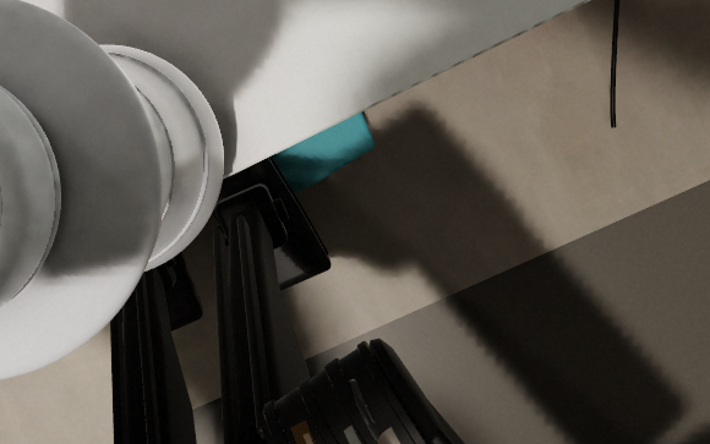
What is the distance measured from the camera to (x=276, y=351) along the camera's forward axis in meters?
0.705

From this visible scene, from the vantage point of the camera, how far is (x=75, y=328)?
0.577 ft

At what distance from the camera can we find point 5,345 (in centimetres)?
17.3

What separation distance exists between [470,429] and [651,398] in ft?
0.610

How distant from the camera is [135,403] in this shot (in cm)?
73.4

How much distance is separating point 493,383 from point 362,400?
595 mm

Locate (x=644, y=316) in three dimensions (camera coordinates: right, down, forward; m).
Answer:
(0.292, 0.095, 1.123)

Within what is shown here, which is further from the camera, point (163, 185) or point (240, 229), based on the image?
point (240, 229)

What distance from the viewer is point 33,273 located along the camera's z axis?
6.28 inches

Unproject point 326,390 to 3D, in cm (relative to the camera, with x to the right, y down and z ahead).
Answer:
(-1.5, 8.7, 56.3)

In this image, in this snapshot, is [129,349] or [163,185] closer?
[163,185]

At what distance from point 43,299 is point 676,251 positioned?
3.341ft

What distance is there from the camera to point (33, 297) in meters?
0.169

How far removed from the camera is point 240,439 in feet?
1.924

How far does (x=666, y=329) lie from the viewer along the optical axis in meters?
1.125

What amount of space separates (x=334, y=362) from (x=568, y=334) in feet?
1.929

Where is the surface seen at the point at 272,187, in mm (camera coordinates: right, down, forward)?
(-80, -33, 1035)

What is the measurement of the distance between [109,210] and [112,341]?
62.4 cm

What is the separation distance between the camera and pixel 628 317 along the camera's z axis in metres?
1.122
